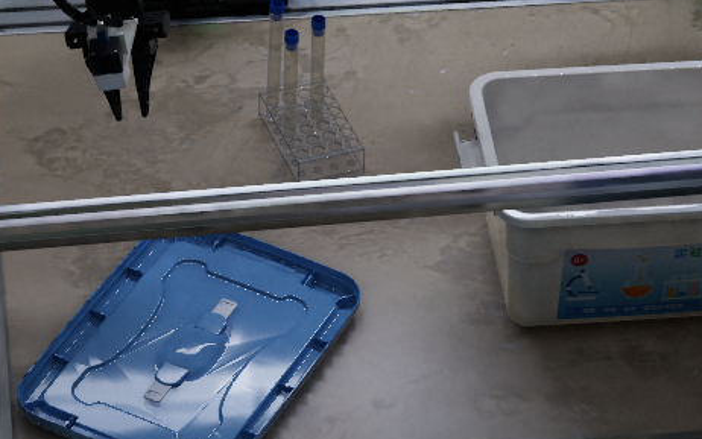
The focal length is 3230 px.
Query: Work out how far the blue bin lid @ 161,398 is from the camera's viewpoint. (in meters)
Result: It's about 3.22 m away.
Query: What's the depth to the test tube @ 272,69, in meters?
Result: 3.50 m from the camera.
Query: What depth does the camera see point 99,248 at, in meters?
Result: 3.40 m from the camera.
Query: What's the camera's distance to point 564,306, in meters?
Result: Looks like 3.30 m.
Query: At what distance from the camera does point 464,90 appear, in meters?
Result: Depth: 3.62 m.
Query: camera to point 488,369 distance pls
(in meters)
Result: Looks like 3.28 m.
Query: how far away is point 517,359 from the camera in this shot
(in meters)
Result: 3.29 m.
